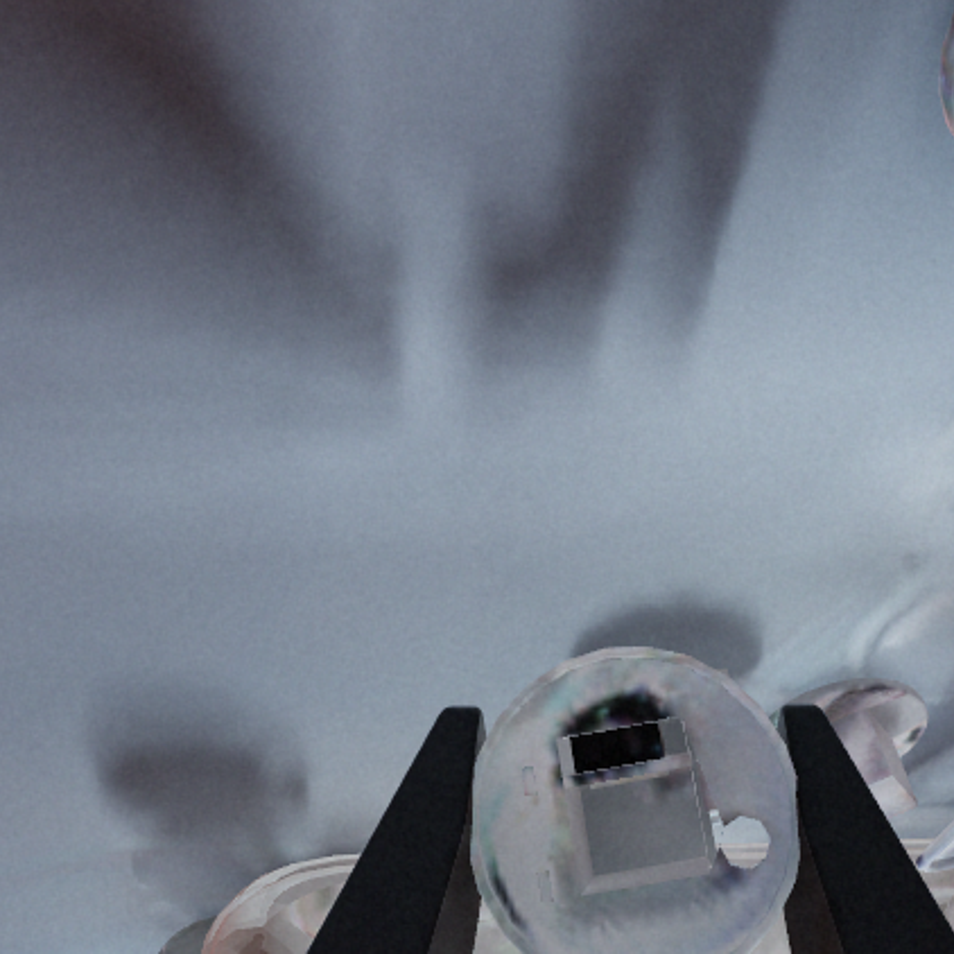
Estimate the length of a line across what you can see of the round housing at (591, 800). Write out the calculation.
Actual size ≈ 3.2 cm
Edge pixels: (473, 800), (795, 800)
Apparent size = 795 − 473 = 322 px
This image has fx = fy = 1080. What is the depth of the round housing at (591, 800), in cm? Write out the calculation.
Distance from the camera = focal length × actual size / apparent size = 1080 × 3.2 / 322 = 10.7 cm
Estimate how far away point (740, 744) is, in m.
0.107
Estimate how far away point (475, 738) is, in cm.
10.9
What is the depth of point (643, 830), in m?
0.119
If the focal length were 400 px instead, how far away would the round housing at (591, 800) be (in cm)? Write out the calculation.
Distance from the camera = focal length × actual size / apparent size = 400 × 3.2 / 322 = 4.0 cm
